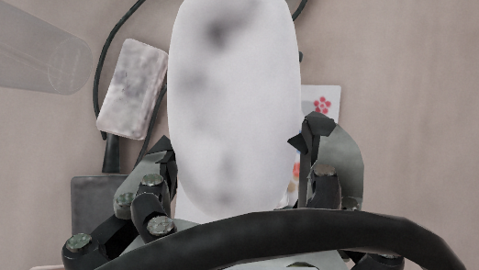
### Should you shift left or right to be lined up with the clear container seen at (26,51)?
left

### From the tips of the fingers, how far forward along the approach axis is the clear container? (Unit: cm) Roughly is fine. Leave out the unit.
18

